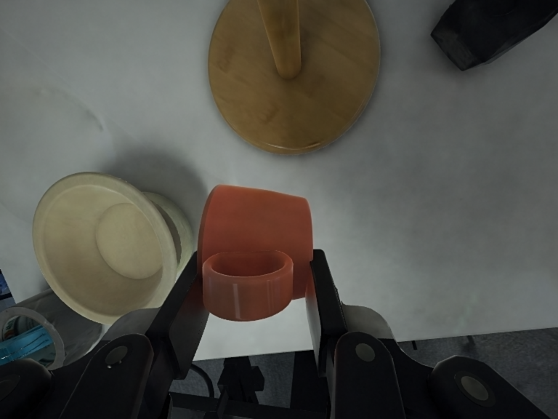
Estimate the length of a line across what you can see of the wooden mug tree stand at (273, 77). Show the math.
True span ≈ 16.0 cm
Edge pixels: (208, 77), (377, 77)
Span in pixels = 377 - 208 = 169 px
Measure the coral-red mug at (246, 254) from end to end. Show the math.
True span ≈ 4.0 cm
Edge pixels: (196, 248), (309, 262)
Span in pixels = √((309 - 196)² + (262 - 248)²) = 114 px
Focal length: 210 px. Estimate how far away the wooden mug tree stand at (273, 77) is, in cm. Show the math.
Depth = focal length × true span / span in pixels = 210 × 16.0 / 169 = 19.9 cm
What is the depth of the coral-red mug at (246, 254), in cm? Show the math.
Depth = focal length × true span / span in pixels = 210 × 4.0 / 114 = 7.4 cm
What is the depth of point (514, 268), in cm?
22.0
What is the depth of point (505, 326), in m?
0.232
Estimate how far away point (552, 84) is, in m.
0.189
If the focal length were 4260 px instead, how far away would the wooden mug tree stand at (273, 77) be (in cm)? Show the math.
Depth = focal length × true span / span in pixels = 4260 × 16.0 / 169 = 403.3 cm
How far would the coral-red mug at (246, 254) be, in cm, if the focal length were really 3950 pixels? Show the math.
Depth = focal length × true span / span in pixels = 3950 × 4.0 / 114 = 138.6 cm
